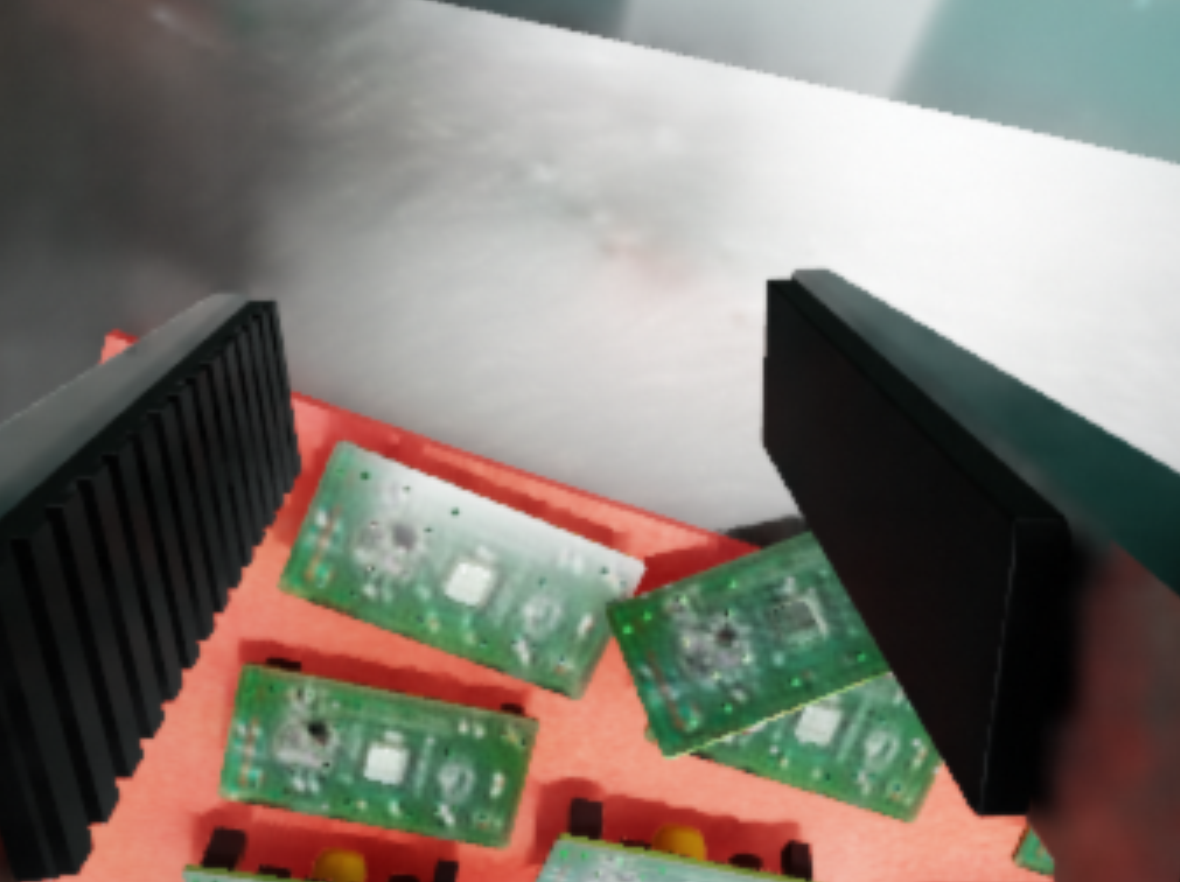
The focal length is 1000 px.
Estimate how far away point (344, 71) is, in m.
0.151
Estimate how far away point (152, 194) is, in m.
0.159
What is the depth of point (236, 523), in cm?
9.2
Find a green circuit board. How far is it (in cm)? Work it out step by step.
Pixel: (432, 771)
Edges: (231, 725), (524, 780)
Size in pixels = √((524 - 231)² + (780 - 725)²) = 298 px
Actual size ≈ 5.6 cm
Depth = focal length · actual size / size in pixels = 1000 · 5.6 / 298 = 18.8 cm
